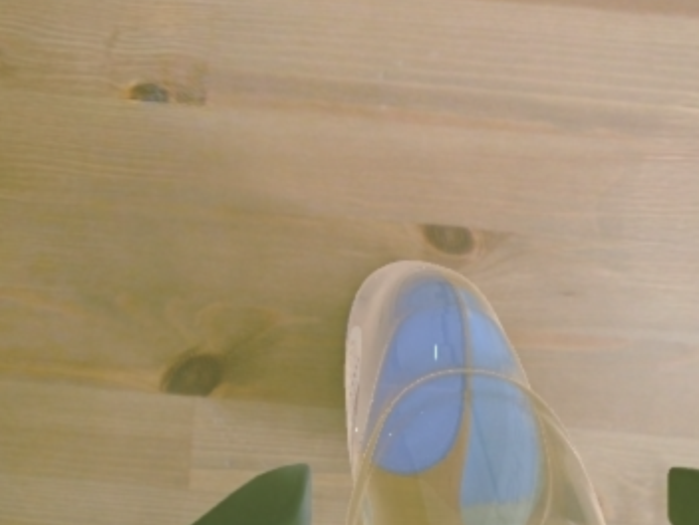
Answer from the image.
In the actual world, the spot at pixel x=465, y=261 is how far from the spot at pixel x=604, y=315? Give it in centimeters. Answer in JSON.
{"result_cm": 7.2}

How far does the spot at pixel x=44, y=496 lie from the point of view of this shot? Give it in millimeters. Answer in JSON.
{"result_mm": 316}

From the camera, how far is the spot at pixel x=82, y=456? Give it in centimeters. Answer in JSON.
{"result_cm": 31.4}

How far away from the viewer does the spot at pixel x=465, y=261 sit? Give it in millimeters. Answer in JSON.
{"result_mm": 308}

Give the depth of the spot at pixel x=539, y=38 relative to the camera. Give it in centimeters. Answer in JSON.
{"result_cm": 30.1}

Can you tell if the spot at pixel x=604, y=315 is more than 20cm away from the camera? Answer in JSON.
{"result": true}

